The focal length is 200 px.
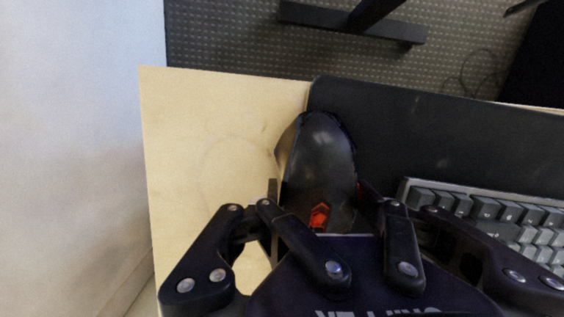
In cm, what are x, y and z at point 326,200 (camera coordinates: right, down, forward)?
(3.2, 3.0, 14.1)

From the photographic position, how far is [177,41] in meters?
0.82

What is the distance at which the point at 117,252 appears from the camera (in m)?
0.62

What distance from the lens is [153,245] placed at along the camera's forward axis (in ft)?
0.67

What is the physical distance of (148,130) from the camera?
0.17 m

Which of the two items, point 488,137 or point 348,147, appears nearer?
point 348,147

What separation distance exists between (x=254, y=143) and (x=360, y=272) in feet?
0.44

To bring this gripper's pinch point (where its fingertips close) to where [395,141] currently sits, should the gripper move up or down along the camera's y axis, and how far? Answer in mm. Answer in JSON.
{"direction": "up", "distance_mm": 39}

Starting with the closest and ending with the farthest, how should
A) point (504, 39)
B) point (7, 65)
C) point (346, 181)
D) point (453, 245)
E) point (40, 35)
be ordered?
point (453, 245) → point (346, 181) → point (7, 65) → point (40, 35) → point (504, 39)

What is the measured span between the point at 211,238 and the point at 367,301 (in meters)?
0.06

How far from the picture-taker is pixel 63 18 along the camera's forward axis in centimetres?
41.3

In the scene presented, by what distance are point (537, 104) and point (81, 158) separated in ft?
5.14

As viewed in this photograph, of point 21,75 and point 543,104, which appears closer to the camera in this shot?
point 21,75

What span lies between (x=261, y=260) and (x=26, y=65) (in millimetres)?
537

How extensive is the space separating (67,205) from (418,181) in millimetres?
676

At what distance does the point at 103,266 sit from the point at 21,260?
0.762ft

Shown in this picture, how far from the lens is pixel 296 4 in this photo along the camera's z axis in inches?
29.32

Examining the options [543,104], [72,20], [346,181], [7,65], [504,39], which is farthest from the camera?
[504,39]

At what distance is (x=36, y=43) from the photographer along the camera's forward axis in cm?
36.9

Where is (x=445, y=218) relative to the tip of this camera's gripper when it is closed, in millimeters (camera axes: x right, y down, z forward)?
(59, 8, -64)

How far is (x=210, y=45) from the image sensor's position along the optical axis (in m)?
0.83

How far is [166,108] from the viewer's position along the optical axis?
170mm

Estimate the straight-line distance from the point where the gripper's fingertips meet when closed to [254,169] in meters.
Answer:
0.06

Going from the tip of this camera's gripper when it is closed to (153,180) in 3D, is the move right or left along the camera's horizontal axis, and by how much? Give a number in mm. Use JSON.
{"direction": "left", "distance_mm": 148}

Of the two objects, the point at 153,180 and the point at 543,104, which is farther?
the point at 543,104

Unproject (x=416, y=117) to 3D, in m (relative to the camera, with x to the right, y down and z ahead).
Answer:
(0.123, -0.037, 0.182)

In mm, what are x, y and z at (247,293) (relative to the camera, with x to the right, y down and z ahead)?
(-39, 155, 228)
